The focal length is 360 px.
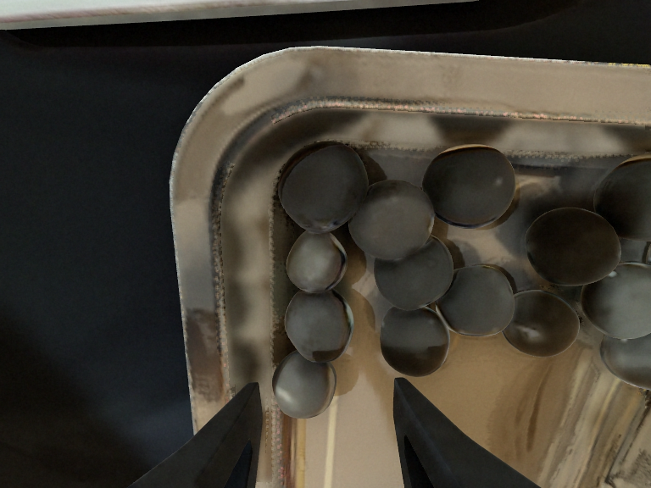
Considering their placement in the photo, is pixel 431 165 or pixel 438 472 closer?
pixel 438 472

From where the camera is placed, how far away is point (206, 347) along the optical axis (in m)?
0.11

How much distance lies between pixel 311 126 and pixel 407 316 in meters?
0.08

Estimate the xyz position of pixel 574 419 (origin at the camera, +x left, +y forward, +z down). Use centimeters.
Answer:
(-12.7, 18.1, 9.0)

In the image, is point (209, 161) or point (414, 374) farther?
point (414, 374)

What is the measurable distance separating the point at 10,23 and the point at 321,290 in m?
0.13

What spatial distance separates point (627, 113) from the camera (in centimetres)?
8.8

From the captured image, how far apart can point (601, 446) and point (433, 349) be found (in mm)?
135

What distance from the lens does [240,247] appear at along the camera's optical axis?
11.5cm

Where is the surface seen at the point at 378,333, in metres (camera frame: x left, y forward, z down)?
(-0.024, 0.162, 0.041)

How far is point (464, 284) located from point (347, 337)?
0.156 ft

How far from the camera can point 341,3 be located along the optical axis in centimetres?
10.5

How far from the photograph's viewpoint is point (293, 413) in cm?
14.3

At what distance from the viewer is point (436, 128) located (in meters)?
0.10

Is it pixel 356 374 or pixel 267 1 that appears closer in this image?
pixel 267 1

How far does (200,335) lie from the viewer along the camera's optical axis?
0.361 ft

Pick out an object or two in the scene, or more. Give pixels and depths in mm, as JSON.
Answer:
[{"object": "grey ball", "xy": [314, 388], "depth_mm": 140}]

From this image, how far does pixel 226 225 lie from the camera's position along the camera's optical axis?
104 mm
